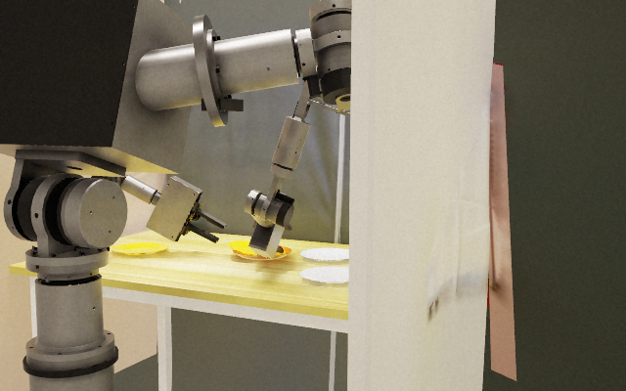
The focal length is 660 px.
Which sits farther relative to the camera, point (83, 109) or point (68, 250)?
point (68, 250)

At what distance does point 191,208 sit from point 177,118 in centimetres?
60.7

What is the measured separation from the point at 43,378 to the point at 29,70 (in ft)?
1.552

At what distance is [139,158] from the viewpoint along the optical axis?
979 millimetres

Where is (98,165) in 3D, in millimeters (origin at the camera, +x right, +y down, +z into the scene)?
(-331, -46, 1015)

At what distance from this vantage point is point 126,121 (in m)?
0.945

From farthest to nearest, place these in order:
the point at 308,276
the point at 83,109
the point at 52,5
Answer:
1. the point at 308,276
2. the point at 52,5
3. the point at 83,109

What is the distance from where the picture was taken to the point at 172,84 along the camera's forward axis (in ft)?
3.149

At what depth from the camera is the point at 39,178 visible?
3.391 ft

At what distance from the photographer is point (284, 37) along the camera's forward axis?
37.92 inches

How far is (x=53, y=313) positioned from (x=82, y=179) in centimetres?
21.0

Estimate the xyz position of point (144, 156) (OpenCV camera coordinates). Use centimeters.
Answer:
(-25.3, -5.8, 98.5)

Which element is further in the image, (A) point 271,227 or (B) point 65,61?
(A) point 271,227

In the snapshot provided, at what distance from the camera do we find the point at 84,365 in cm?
101.2

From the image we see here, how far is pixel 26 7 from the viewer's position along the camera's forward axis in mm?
1042

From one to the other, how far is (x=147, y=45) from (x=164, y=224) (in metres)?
0.740

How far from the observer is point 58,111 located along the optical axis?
970mm
